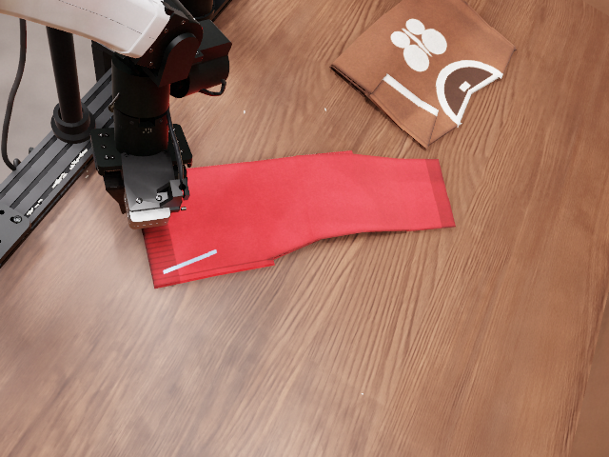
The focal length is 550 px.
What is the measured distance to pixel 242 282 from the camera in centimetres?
71.7

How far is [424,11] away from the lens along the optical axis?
38.42 inches

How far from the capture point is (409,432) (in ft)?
2.278

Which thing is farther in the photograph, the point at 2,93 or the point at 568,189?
the point at 2,93

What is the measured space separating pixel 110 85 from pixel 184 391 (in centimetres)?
42.4

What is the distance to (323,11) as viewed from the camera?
0.940m

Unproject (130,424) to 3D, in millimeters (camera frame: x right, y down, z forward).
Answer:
(-195, 220, 620)

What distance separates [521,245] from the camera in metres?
0.852

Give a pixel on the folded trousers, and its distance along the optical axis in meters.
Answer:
[291, 211], 0.761 meters

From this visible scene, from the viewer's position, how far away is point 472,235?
836 millimetres

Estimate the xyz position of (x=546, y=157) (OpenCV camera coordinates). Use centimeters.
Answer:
(41.1, -12.0, 93.7)

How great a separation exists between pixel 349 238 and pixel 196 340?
25.5 centimetres

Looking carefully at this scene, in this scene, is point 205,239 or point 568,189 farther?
point 568,189

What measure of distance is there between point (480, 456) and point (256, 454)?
0.949 feet

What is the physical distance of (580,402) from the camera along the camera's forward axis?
771 millimetres

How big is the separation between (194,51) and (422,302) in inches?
18.02

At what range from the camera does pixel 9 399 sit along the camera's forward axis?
600mm

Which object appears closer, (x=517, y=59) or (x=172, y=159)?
(x=172, y=159)
